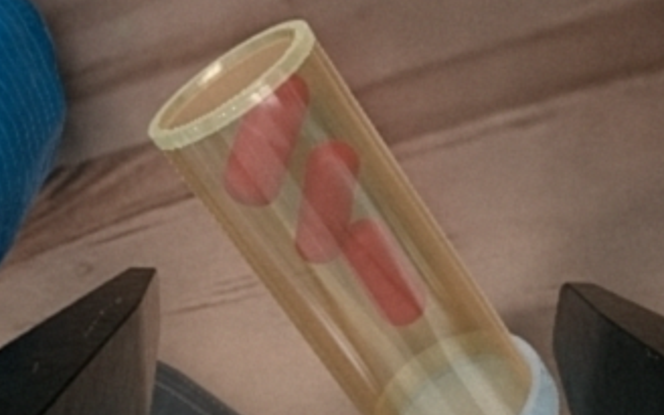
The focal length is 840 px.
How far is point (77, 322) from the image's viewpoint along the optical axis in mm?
85

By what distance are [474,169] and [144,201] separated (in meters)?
0.048

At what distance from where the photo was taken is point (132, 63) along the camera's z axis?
4.37 inches

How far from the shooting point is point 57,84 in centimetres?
10.8

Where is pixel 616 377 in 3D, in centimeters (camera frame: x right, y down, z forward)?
(3.0, 1.8, 9.4)

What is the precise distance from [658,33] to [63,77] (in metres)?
0.076

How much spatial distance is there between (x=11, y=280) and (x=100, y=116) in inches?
1.46

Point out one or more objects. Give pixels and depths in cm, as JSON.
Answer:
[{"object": "orange pill bottle", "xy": [399, 359], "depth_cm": 10.4}]

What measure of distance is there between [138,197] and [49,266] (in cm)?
2.2

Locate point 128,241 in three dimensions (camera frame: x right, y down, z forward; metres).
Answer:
(-0.032, 0.005, 0.128)

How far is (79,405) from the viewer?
7.4 centimetres

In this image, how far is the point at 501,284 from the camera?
0.414 ft

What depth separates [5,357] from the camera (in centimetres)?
7.6

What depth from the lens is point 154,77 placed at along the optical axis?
112mm

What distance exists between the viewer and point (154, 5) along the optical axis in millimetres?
106
